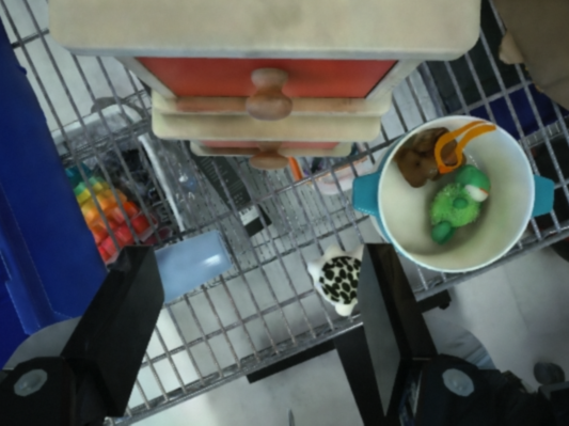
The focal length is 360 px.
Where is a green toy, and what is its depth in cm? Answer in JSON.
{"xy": [448, 219], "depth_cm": 32.7}
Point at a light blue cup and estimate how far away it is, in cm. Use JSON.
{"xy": [199, 269], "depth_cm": 31.3}
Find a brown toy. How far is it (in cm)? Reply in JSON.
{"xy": [426, 160], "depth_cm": 31.5}
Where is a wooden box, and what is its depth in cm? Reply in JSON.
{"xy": [255, 142], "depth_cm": 30.2}
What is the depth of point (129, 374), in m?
0.085
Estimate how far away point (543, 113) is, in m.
0.728
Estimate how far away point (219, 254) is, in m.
0.315
